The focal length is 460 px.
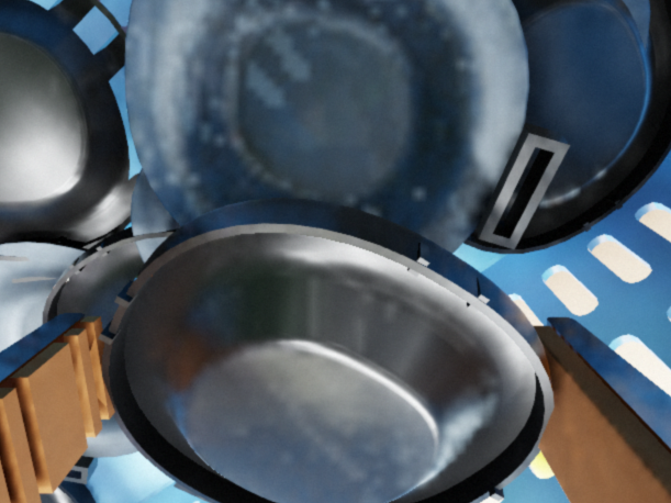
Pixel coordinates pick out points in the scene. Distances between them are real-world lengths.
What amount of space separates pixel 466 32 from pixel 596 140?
0.140ft

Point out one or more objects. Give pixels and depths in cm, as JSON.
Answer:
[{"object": "dark round dish", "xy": [239, 310], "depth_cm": 5.6}]

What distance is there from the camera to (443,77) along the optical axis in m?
0.070

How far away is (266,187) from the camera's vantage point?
8.7 cm

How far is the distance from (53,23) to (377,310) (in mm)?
90

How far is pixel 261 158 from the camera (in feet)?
0.278

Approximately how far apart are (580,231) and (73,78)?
0.112 meters

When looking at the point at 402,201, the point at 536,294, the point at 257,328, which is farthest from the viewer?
the point at 536,294

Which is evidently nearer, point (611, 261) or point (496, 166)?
point (496, 166)

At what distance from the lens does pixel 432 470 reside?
0.208ft

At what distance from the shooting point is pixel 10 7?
0.298 feet

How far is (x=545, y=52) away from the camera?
7.9 centimetres

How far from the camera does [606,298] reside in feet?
0.299

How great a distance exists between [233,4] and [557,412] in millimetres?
72

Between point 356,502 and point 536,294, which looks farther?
point 536,294

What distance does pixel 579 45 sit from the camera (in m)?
0.080

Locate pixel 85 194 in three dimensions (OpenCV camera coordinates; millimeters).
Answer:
(-55, -13, 102)

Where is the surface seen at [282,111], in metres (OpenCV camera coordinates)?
(-0.009, -0.024, 0.080)
